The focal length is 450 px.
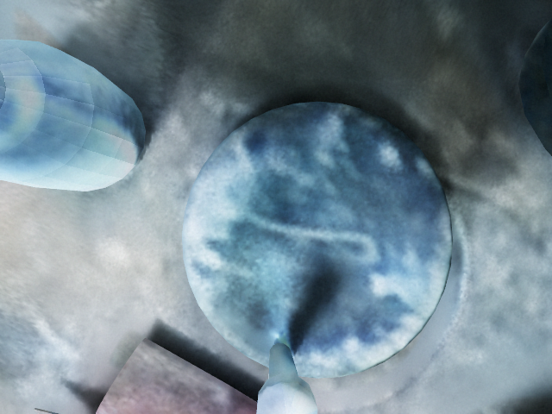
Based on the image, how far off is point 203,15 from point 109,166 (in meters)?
0.075

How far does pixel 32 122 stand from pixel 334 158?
0.317ft

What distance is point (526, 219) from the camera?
0.179 meters

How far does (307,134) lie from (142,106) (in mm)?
69

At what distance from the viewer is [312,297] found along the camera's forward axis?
16.2cm

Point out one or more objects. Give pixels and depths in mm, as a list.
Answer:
- mottled round lid [330,185]: 164 mm

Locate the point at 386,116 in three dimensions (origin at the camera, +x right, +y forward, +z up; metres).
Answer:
(0.044, 0.181, 0.036)

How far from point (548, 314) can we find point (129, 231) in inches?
6.64

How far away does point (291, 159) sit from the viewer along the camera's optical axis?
0.165 metres

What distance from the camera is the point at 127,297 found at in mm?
181

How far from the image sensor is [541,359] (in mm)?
177

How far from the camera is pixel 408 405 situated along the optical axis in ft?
0.582

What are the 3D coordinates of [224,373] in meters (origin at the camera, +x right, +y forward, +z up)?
(-0.020, 0.179, -0.066)

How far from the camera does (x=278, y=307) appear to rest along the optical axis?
0.162 meters

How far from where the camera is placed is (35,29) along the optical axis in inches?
7.30
